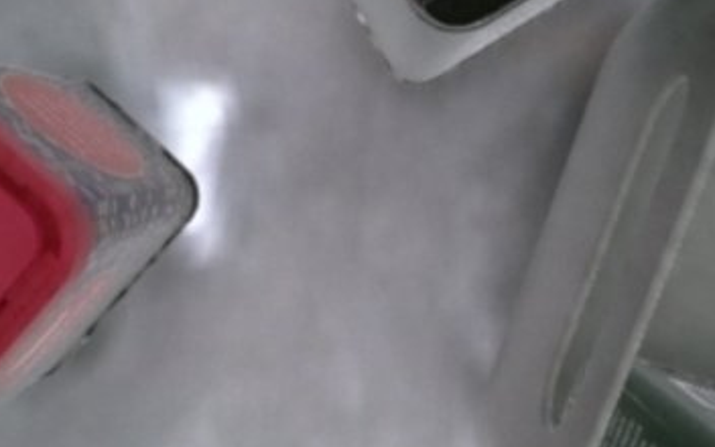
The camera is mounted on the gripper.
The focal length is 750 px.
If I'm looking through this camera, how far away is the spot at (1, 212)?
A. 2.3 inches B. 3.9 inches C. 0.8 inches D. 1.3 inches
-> B
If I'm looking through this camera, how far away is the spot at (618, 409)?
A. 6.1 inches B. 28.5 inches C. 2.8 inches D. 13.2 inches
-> A
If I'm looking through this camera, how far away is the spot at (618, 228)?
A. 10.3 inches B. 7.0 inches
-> B
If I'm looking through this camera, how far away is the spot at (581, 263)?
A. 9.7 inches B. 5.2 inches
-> B
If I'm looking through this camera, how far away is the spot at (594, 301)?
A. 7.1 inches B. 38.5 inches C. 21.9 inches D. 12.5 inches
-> A
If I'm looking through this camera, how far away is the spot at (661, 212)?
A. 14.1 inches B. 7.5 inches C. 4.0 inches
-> C
